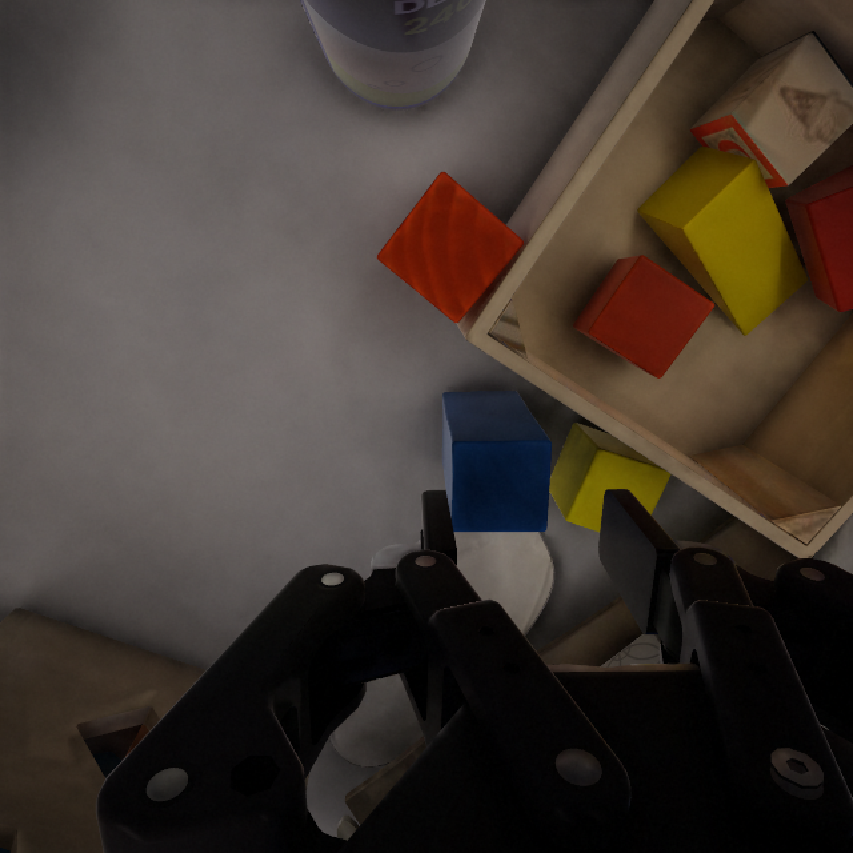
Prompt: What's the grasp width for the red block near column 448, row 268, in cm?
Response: 2.9 centimetres

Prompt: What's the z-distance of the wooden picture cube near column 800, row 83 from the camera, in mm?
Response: 179 millimetres

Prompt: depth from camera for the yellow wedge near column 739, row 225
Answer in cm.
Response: 20.0 centimetres

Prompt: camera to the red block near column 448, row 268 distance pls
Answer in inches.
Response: 6.5 inches

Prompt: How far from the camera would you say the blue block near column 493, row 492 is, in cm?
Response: 18.4 centimetres

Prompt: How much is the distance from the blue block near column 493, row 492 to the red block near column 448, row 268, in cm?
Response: 6.7 centimetres

